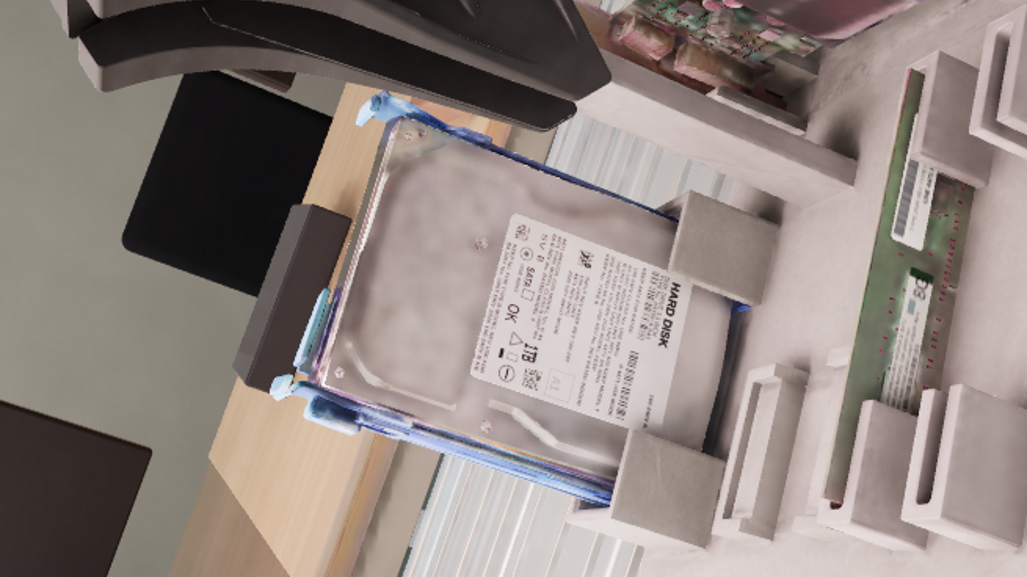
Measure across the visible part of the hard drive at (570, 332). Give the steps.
True span ~ 14.4 cm
Opposite edges: (345, 255), (718, 383)
Span in the image = sqrt((718 - 345)**2 + (383 - 255)**2) = 394 px
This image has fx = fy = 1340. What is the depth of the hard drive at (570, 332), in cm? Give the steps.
Distance = focal length * true span / span in the image = 1340 * 14.4 / 394 = 49.0 cm
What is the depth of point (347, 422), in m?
0.452
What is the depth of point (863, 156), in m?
0.467
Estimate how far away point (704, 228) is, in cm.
49.4
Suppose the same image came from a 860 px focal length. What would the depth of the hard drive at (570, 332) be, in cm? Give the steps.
Distance = focal length * true span / span in the image = 860 * 14.4 / 394 = 31.4 cm
